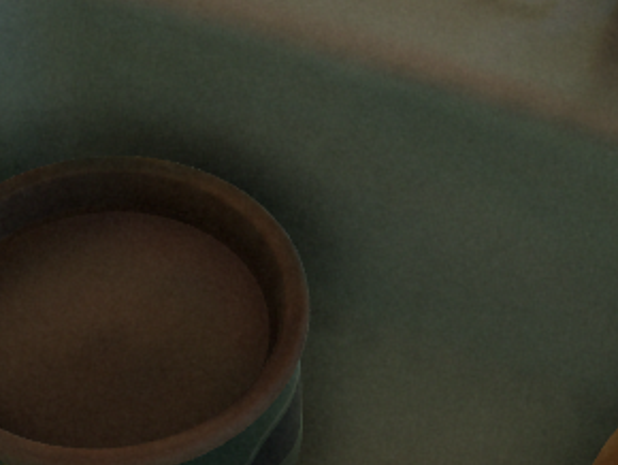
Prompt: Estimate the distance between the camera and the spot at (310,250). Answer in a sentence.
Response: In camera coordinates, the spot at (310,250) has a depth of 52.7 cm.

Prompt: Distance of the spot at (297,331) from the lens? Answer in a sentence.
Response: Relative to the camera, the spot at (297,331) sits at a depth of 48.9 cm.

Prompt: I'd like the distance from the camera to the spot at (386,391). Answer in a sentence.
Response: Looking through the camera, the spot at (386,391) is about 52.3 cm away.

